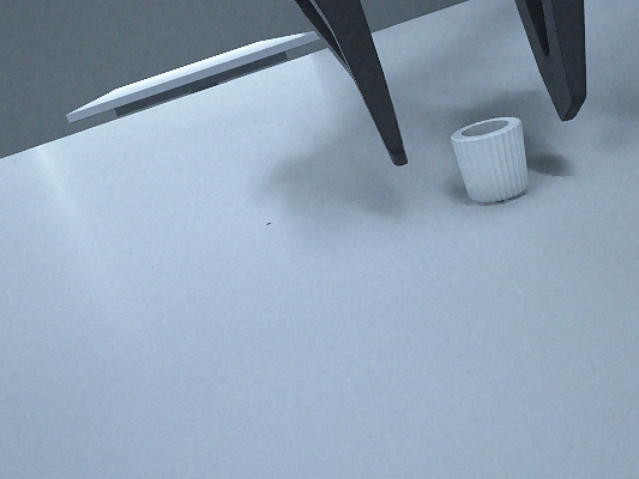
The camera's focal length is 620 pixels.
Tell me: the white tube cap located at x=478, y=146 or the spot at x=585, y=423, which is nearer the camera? The spot at x=585, y=423.
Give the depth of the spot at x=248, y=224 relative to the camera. About 0.191 m.
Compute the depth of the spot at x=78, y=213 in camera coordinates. About 0.294 m.
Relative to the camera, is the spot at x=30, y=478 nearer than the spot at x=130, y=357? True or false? True.
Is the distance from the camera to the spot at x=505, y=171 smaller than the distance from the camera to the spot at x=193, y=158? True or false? True.
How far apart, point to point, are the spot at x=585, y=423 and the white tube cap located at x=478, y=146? About 0.079 m.
